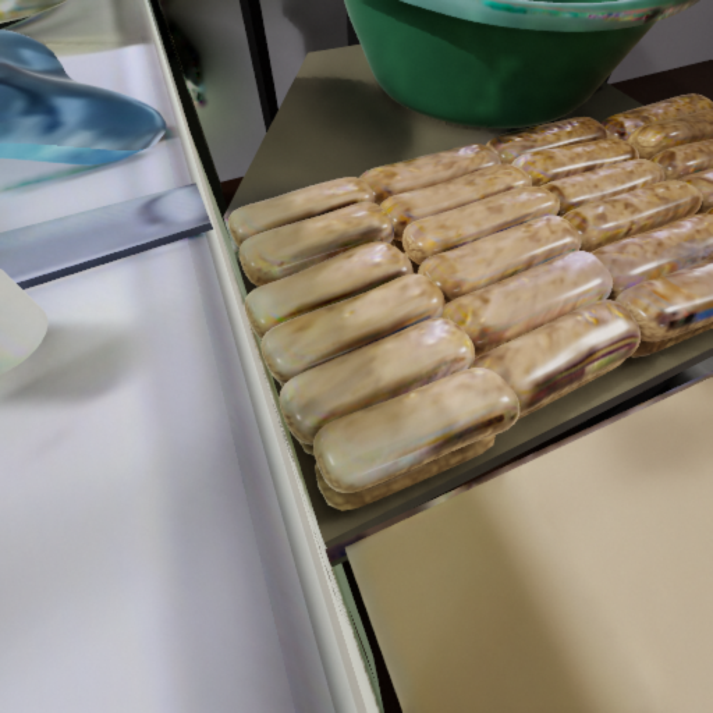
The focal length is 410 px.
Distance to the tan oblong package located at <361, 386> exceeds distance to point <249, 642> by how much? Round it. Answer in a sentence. Subtracting the depth of point <249, 642> from that of the tan oblong package located at <361, 386> gives 18 cm.
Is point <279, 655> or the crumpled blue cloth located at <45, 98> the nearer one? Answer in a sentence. Between point <279, 655> and the crumpled blue cloth located at <45, 98>, the one more in the foreground is point <279, 655>.
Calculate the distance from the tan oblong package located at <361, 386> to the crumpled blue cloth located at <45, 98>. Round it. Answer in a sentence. The 3D distance between the tan oblong package located at <361, 386> and the crumpled blue cloth located at <45, 98> comes to 23 cm.
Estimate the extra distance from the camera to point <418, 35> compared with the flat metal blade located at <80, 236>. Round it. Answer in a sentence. The depth gap between the flat metal blade located at <80, 236> and the farther point <418, 35> is 30 cm.
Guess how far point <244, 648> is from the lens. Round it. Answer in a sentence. Looking through the camera, point <244, 648> is about 10 cm away.
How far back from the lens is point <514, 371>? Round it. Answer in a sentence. Point <514, 371> is at a depth of 29 cm.
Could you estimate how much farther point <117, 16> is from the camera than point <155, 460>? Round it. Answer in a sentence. Measured from the camera, point <117, 16> sits behind point <155, 460> by 23 cm.
